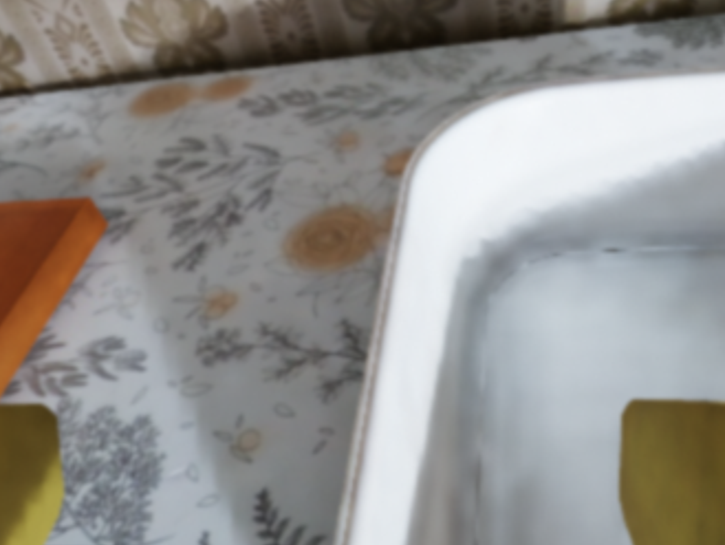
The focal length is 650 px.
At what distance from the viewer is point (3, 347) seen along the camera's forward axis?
25.6 centimetres

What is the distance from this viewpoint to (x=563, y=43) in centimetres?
34.2

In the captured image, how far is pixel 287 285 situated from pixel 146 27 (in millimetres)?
237

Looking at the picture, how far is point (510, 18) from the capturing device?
0.367m

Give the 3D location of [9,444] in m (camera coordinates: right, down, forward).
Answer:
(-0.037, 0.018, 0.073)

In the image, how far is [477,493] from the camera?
182 millimetres

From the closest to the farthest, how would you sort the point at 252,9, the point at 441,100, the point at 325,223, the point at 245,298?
the point at 245,298 → the point at 325,223 → the point at 441,100 → the point at 252,9

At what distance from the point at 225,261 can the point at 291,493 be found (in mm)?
113

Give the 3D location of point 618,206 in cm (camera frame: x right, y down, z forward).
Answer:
(9.2, -2.4, 22.4)

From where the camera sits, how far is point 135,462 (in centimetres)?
22.2

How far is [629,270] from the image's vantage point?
0.224m

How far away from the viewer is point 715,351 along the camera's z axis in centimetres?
19.5

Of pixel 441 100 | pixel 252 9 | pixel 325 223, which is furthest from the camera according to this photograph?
pixel 252 9

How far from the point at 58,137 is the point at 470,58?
0.788 ft

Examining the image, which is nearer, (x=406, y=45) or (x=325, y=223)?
(x=325, y=223)

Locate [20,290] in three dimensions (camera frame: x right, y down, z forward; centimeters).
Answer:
(-13.3, 0.6, 26.7)

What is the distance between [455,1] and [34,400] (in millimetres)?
290

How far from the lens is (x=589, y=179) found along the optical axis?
219 mm

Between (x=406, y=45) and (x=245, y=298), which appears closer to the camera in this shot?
(x=245, y=298)

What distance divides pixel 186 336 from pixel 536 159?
0.481 feet

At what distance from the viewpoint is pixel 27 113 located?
416 mm

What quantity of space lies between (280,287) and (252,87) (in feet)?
0.547
